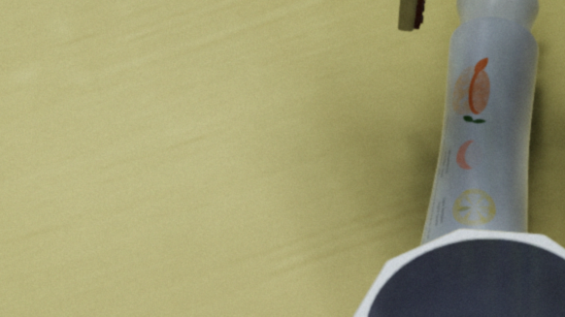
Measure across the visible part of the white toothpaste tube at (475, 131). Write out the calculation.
Real size ≈ 3.2 cm
Edges: (441, 129), (529, 135)
Apparent size = √((529 - 441)² + (135 - 129)²) = 88 px
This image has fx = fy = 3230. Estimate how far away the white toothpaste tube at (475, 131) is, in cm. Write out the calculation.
Distance from the camera = focal length × real size / apparent size = 3230 × 3.2 / 88 = 117.5 cm
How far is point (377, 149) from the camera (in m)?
1.182
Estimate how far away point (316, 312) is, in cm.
113.2
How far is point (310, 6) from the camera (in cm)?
123.5
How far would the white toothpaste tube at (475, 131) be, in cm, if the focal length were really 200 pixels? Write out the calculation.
Distance from the camera = focal length × real size / apparent size = 200 × 3.2 / 88 = 7.3 cm
